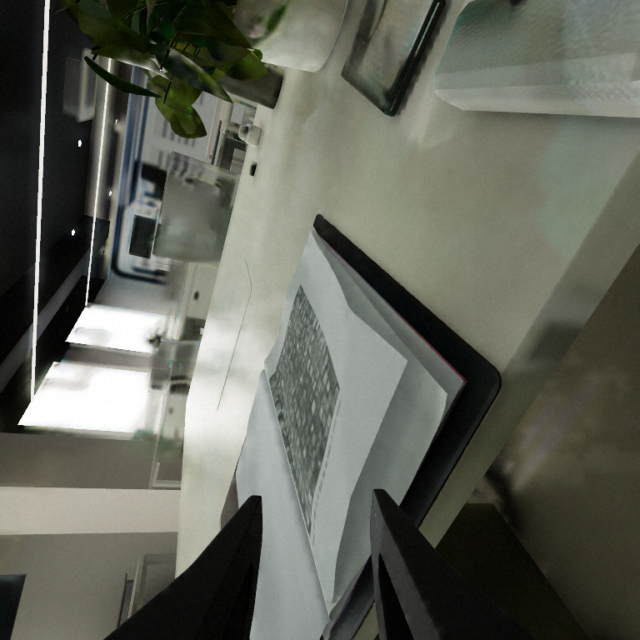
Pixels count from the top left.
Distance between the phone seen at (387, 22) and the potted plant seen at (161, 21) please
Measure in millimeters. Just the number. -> 348
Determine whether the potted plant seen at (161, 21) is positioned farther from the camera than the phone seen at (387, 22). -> yep
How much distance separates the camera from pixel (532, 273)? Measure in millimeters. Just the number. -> 165
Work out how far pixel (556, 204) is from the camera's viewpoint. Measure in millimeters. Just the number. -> 160
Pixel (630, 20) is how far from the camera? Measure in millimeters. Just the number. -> 110
